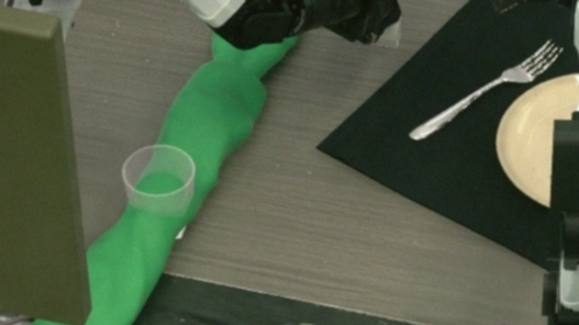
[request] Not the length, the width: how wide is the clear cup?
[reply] 0.2 feet.
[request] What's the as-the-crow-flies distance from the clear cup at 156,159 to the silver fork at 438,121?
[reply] 1.0 feet.
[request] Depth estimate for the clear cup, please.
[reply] 10.3 feet.
